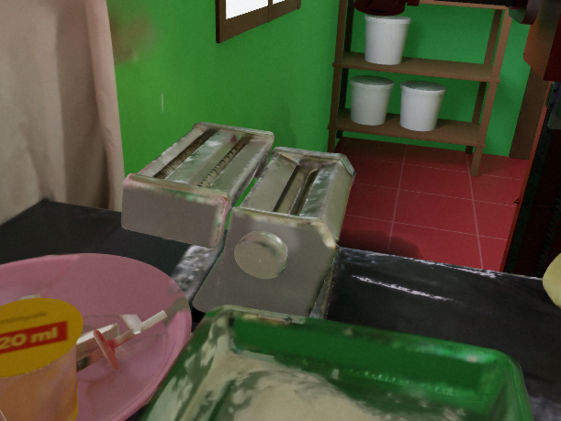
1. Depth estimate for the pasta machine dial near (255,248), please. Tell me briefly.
Somewhere near 40.2 cm.
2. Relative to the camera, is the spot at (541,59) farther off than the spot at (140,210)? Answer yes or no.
Yes
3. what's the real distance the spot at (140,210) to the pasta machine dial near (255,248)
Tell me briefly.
They're about 10.7 cm apart.
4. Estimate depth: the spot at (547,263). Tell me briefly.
Around 107.7 cm.
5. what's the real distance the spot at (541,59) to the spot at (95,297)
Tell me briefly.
Roughly 64.0 cm in a straight line.
